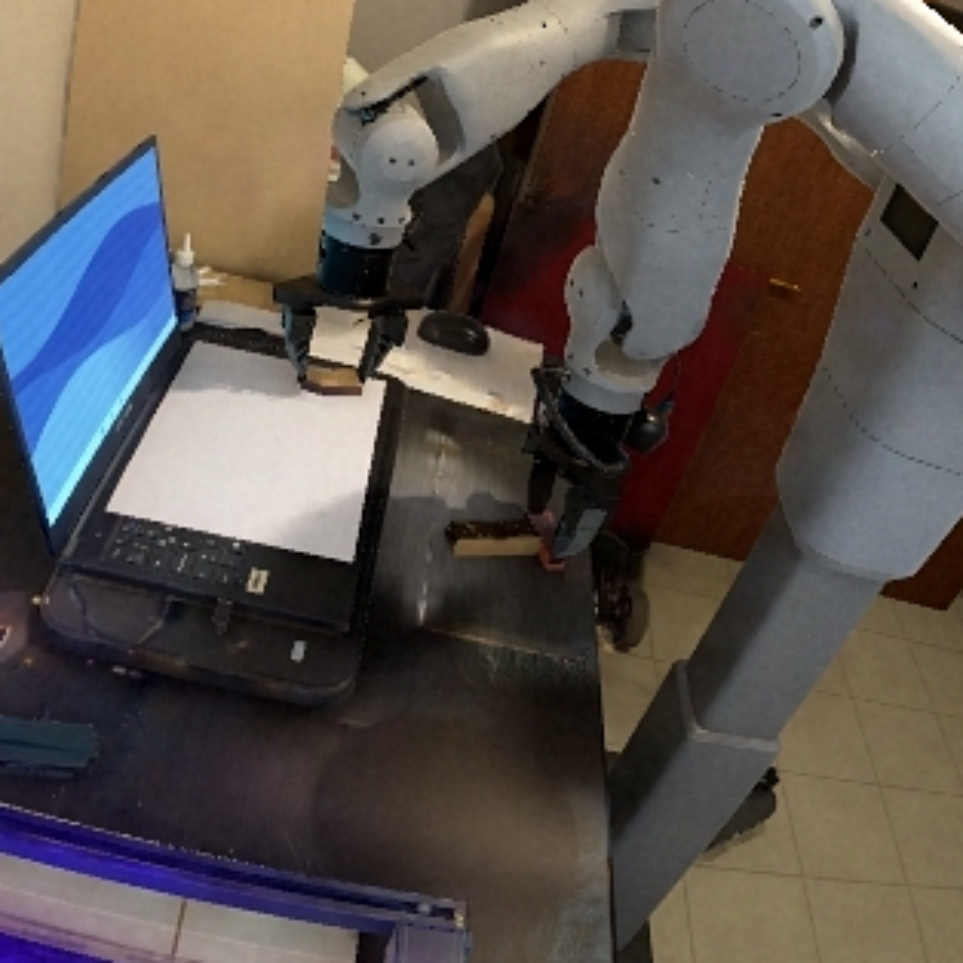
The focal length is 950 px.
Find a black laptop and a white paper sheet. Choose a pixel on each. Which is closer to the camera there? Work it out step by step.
Black laptop: at (87, 354), depth ≈ 71.5 cm
White paper sheet: at (216, 449), depth ≈ 83.2 cm
Depths: 71.5 < 83.2
Closer to the camera: black laptop
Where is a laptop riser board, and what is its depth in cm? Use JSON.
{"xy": [93, 611], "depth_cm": 67.2}
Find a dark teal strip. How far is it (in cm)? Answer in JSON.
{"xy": [65, 746], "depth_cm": 59.7}
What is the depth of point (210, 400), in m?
0.886
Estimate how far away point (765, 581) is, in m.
0.878
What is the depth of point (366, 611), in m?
0.757
